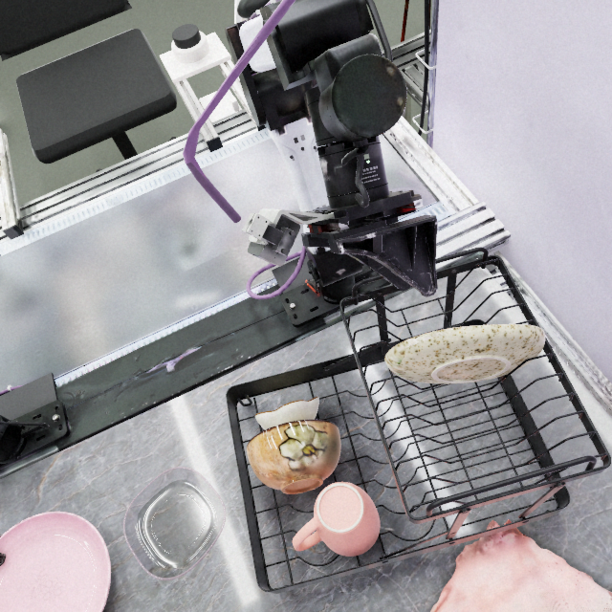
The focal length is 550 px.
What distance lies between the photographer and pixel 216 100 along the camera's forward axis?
0.377 m

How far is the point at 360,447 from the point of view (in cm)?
82.0

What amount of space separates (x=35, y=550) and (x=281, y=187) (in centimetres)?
75.8

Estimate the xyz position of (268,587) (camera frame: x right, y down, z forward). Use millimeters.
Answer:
(-50, 370, 718)

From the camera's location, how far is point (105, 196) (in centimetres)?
118.6

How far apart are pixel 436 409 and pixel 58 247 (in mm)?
817

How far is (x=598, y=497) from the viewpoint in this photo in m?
0.734

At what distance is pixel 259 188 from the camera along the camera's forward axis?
1.122 meters

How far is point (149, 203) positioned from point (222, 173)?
0.165m

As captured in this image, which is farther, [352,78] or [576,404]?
[576,404]

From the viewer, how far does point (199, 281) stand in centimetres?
102.4

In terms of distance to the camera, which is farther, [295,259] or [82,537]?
[295,259]

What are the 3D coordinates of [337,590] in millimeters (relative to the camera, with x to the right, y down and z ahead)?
(41, 379, 727)

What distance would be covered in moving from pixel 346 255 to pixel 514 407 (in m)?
0.328

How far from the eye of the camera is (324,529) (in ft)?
2.135

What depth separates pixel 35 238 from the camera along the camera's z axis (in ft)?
3.786

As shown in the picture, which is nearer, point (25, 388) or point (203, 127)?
point (25, 388)
